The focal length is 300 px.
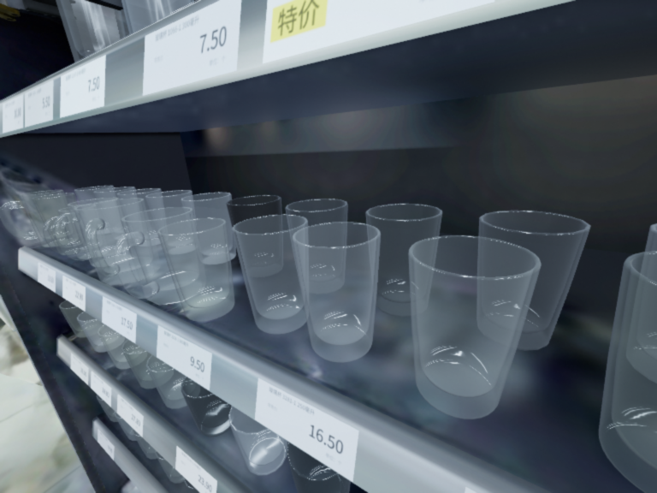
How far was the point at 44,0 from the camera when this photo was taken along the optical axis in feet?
1.104

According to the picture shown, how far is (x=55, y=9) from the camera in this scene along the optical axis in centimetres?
34.4

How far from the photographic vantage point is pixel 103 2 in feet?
1.055

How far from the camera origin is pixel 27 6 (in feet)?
1.064

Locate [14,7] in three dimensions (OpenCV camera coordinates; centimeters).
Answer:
(-34.2, -26.0, 32.1)

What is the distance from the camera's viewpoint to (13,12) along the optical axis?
1.052 feet

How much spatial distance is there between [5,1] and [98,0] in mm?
101

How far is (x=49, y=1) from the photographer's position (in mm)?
339

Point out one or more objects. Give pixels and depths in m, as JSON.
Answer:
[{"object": "glass", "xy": [466, 351], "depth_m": 0.166}]

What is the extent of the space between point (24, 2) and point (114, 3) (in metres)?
0.096

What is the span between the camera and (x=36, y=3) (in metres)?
0.331

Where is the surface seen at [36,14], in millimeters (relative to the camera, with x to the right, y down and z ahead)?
(-334, -265, 338)

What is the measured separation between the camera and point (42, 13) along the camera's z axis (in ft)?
1.110
